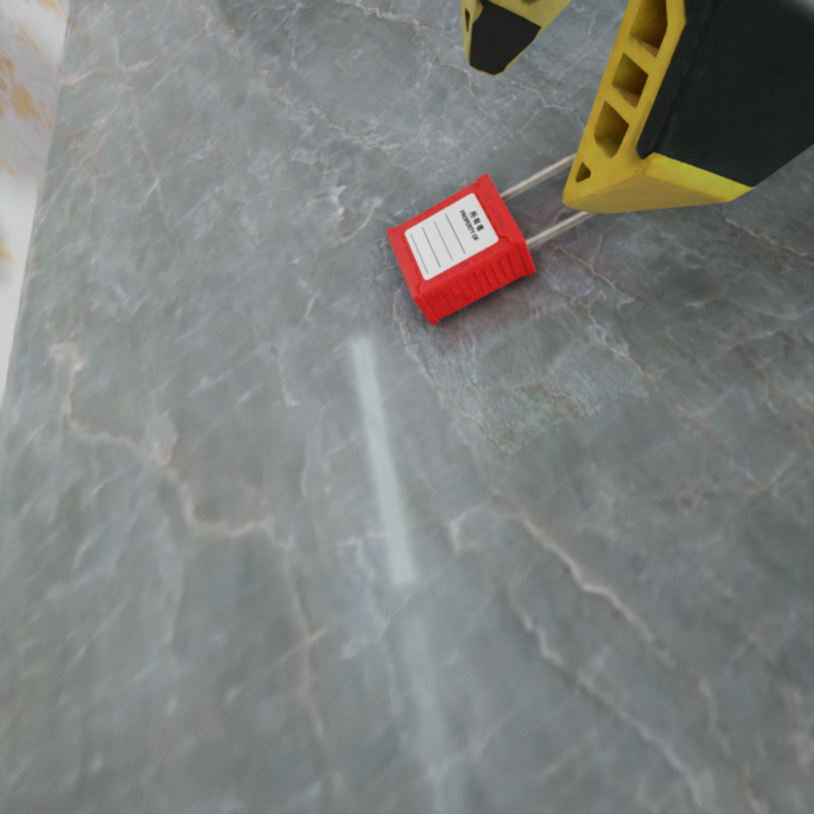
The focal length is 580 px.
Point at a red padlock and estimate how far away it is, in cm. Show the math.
Location: (446, 280)
Opposite edges: (472, 183), (521, 276)
Size in pixels = sqrt((521 - 472)^2 + (276 - 183)^2) = 105 px
Actual size ≈ 4.0 cm
Depth = focal length * actual size / size in pixels = 580 * 4.0 / 105 = 22.1 cm
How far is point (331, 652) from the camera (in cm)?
19.2
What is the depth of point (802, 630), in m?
0.146
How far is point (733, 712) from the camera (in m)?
0.145
